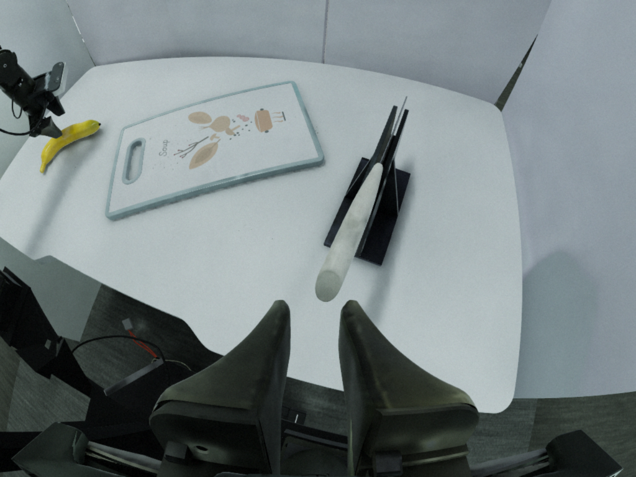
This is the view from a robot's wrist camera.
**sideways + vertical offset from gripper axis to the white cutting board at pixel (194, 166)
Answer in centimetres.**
Shift 20.0 cm left and 3.3 cm up.

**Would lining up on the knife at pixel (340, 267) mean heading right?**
yep

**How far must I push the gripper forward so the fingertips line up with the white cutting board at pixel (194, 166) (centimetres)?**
About 34.2 cm along the axis.

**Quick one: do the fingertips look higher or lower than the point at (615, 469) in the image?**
In the image, the fingertips appear higher than the point at (615, 469).

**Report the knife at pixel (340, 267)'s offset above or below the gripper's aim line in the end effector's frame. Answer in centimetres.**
You'd move 1.7 cm down.

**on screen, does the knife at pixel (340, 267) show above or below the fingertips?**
In the camera image, the knife at pixel (340, 267) is above the fingertips.

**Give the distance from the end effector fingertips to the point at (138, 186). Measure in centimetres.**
Close to 43.4 cm.

